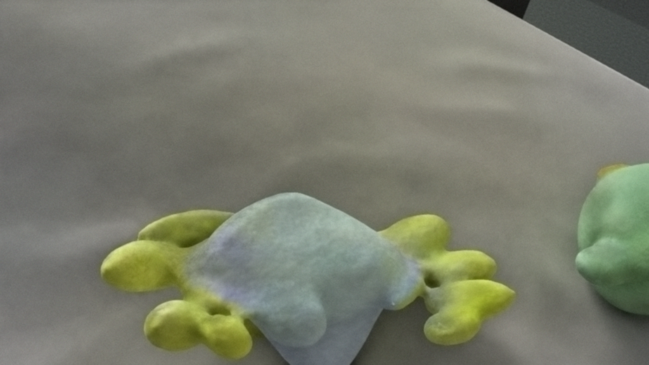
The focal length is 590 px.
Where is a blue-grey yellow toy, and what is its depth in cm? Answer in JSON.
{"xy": [277, 281], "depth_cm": 17.8}
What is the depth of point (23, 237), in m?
0.245
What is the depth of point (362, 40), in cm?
35.6
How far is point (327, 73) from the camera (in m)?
0.333
